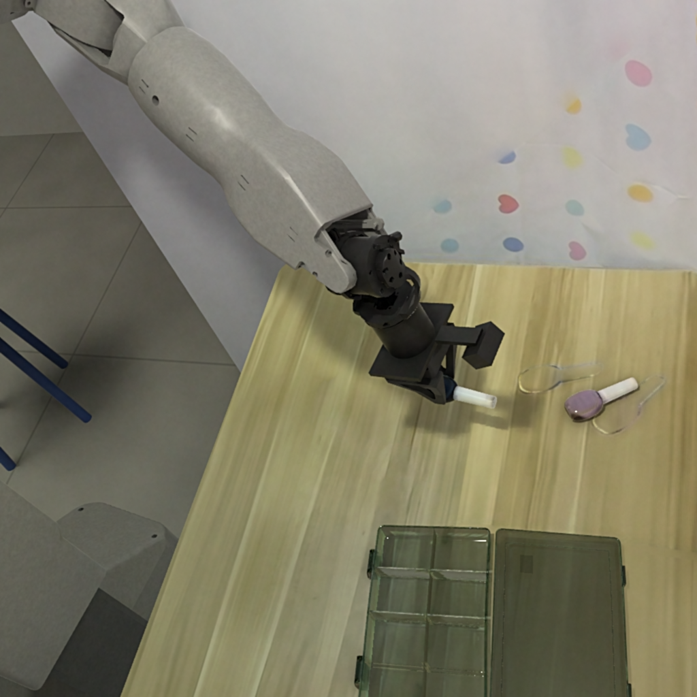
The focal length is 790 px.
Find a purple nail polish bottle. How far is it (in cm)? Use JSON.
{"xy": [587, 403], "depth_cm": 94.2}
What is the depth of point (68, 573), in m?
0.993
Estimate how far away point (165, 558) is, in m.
1.456
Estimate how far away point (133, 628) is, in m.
1.162
